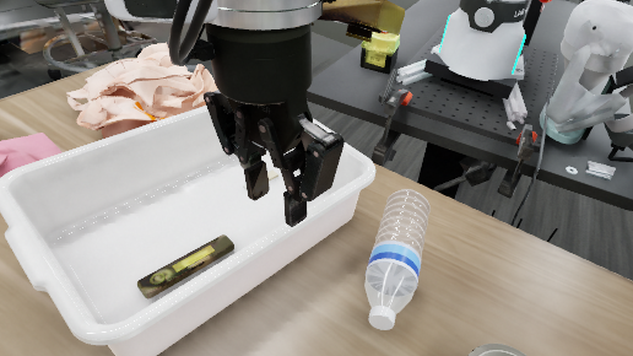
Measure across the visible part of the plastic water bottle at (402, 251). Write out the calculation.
Actual size: about 5.9 cm
Opposite edges: (374, 244), (421, 256)
Apparent size = sqrt((421 - 374)^2 + (256 - 244)^2) = 49 px
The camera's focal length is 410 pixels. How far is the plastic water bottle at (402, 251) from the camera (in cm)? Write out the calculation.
Depth = focal length * actual size / apparent size = 410 * 5.9 / 49 = 49.4 cm
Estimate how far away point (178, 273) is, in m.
0.47
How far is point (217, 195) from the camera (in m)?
0.60
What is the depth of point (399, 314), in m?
0.49
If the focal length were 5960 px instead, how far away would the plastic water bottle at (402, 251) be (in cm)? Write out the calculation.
Depth = focal length * actual size / apparent size = 5960 * 5.9 / 49 = 717.6 cm
